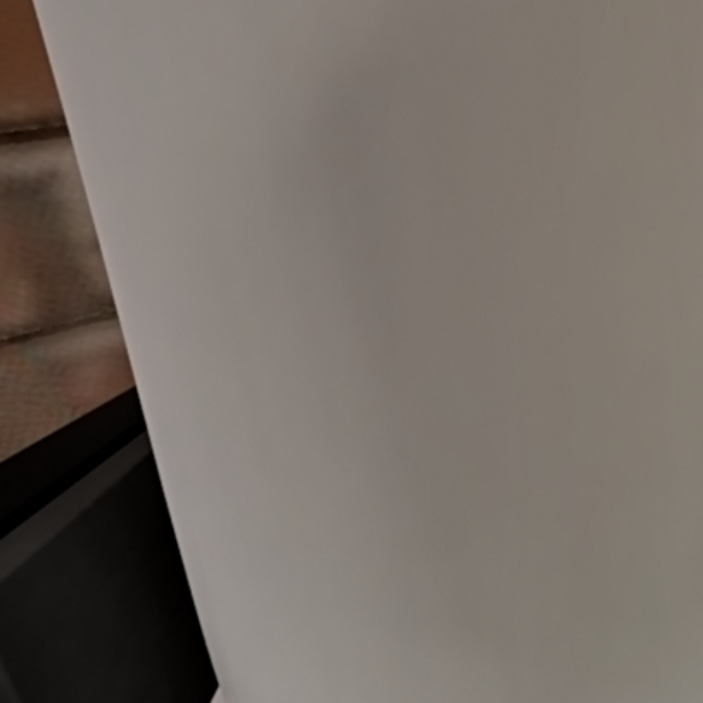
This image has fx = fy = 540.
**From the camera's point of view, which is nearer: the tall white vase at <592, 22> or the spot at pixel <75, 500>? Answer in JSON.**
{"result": "tall white vase at <592, 22>"}

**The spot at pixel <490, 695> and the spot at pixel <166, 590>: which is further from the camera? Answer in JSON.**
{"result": "spot at pixel <166, 590>"}

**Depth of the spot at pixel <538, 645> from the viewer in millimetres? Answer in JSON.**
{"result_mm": 26}

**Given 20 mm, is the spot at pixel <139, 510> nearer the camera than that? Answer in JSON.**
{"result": false}

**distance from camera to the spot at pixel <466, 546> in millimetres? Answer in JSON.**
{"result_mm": 24}

